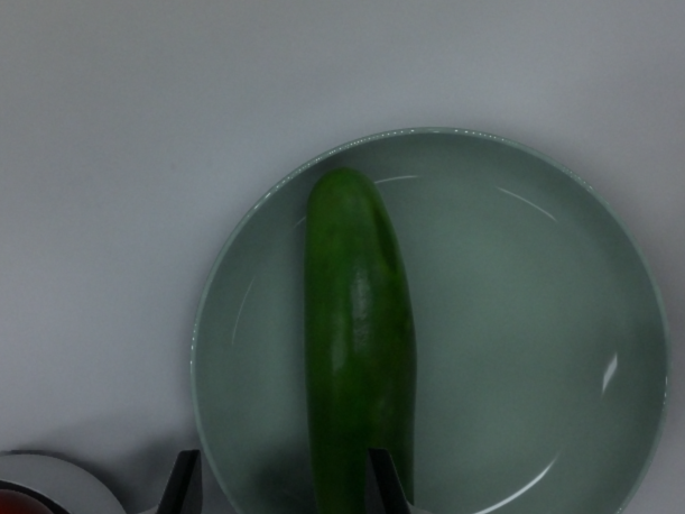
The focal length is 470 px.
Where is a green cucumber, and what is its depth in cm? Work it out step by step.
Location: (372, 366)
Edges: (303, 369), (417, 369)
Apparent span = 417 - 303 = 114 px
Real span ~ 4.5 cm
Distance from the camera = focal length * real span / apparent span = 470 * 4.5 / 114 = 18.6 cm
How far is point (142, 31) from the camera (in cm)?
21.9
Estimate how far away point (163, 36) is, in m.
0.22
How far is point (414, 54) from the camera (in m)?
0.22
